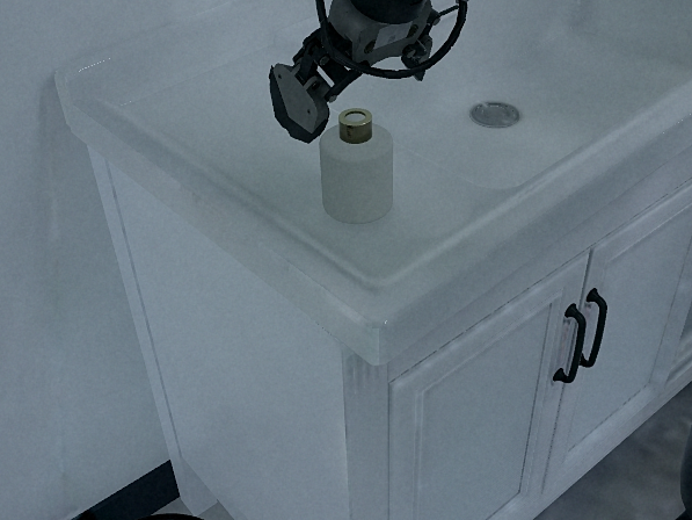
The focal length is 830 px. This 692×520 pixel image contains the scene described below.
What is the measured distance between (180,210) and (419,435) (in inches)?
13.03

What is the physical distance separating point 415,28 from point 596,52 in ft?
2.411

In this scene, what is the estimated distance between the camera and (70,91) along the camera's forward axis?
895 mm

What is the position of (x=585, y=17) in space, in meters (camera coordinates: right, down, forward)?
(0.373, -0.377, 1.295)

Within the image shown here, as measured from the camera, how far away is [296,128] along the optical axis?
64.4 cm

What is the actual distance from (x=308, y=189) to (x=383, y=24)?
0.242 metres

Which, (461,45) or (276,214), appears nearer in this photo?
(276,214)

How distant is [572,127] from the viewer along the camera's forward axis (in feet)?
3.661

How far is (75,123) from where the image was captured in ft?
3.004

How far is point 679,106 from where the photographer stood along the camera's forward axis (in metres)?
0.851

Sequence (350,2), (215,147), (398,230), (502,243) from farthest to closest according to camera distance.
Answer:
(215,147) → (398,230) → (502,243) → (350,2)

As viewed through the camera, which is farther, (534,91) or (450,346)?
(534,91)

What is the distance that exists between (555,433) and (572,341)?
0.564 feet

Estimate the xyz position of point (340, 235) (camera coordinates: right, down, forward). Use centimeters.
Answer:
(-0.5, -2.3, 74.8)

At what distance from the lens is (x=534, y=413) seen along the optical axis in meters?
1.033

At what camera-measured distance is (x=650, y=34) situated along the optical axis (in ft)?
4.042

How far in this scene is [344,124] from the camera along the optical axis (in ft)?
2.331
